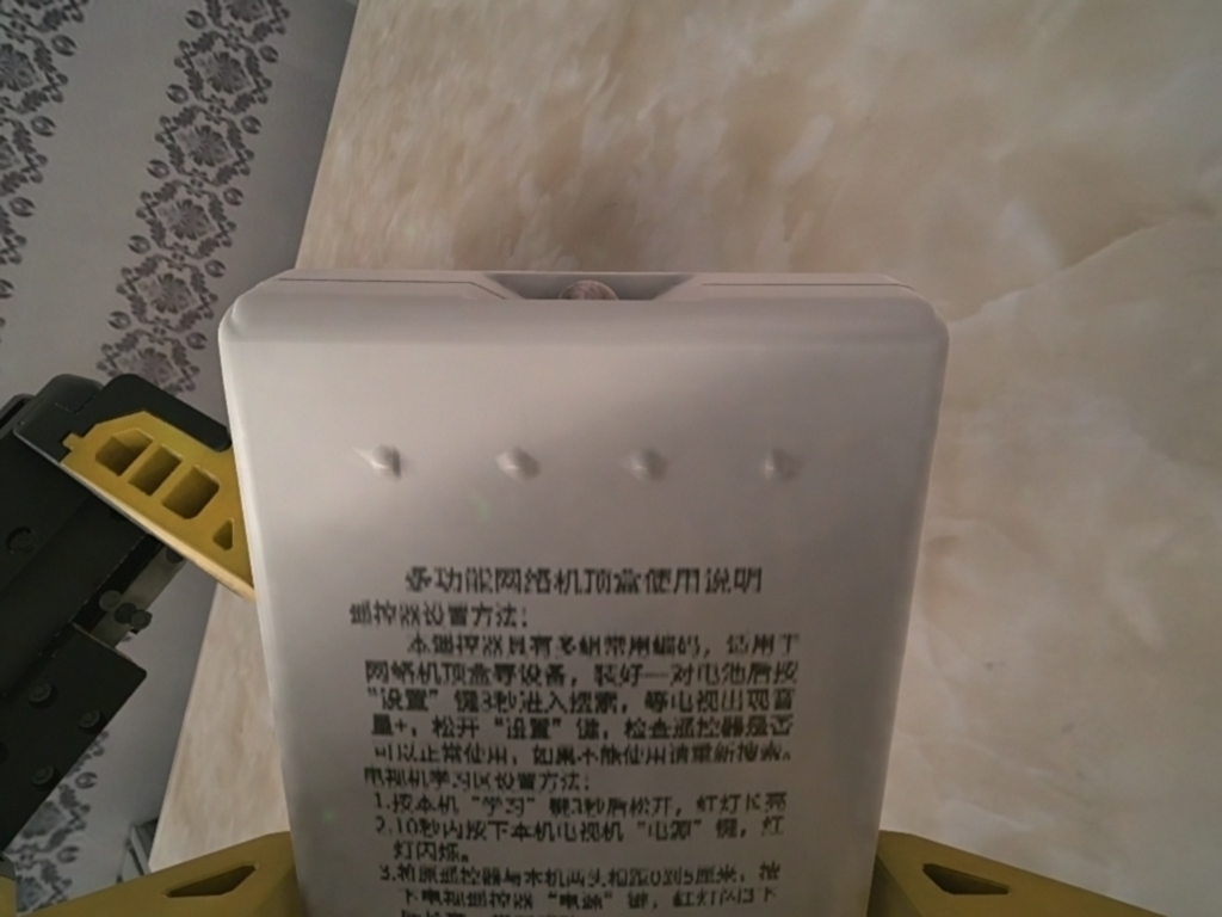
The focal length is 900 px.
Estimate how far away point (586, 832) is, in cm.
6.8
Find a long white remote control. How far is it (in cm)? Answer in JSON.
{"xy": [491, 625], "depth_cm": 6.3}
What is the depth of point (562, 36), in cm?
43.7
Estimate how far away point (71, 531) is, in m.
0.224
